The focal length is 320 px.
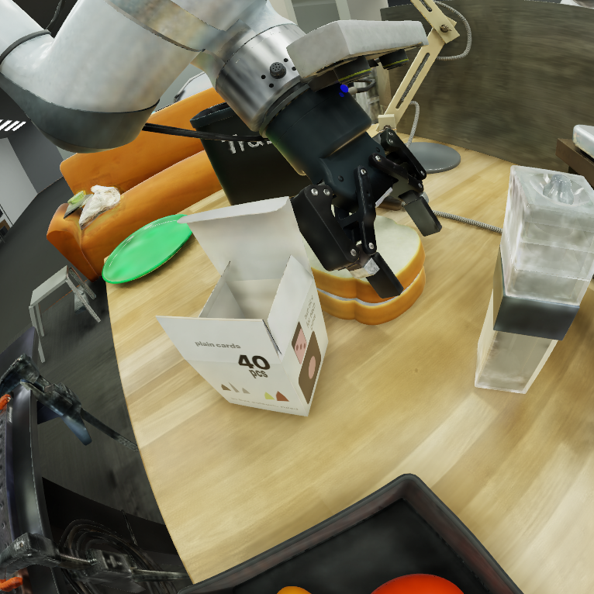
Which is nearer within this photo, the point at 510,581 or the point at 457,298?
the point at 510,581

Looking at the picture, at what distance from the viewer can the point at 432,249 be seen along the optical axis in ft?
1.077

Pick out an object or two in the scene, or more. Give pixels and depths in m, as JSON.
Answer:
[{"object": "green plate", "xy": [158, 250], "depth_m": 0.462}, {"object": "clear bottle", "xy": [540, 310], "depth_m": 0.135}, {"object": "open white carton", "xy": [264, 316], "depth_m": 0.270}]

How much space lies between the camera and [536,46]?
27.6 cm

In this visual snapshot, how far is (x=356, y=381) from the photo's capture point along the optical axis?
0.240 m

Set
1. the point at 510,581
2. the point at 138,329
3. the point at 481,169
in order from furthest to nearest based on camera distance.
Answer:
the point at 481,169 > the point at 138,329 > the point at 510,581

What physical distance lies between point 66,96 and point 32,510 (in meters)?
0.366

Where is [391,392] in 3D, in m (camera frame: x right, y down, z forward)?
(0.071, 0.072, 0.225)

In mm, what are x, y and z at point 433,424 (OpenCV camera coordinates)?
(96, 89, 198)

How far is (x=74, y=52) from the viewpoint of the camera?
0.111 m

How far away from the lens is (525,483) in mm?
146

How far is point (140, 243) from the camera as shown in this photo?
0.499 meters

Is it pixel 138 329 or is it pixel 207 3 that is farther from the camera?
pixel 138 329

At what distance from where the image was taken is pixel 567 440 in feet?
0.500

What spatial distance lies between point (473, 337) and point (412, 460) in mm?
116

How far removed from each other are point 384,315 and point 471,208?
226 mm

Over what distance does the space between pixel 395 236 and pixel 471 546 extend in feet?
0.845

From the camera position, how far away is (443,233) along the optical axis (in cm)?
34.4
